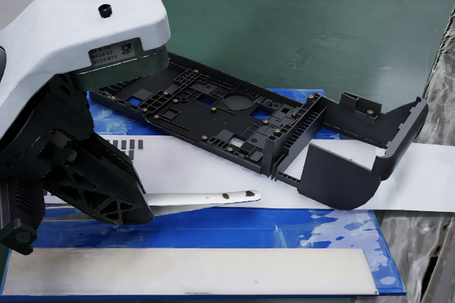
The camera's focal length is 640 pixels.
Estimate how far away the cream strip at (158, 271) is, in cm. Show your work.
Real size ≈ 19.2 cm
Endpoints: (7, 271), (371, 271)
Apparent size = 371 - 7 = 364 px
Distance = focal length · real size / apparent size = 640 · 19.2 / 364 = 33.8 cm
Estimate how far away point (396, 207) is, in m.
0.380
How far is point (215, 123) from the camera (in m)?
0.430
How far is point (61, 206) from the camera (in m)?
0.332
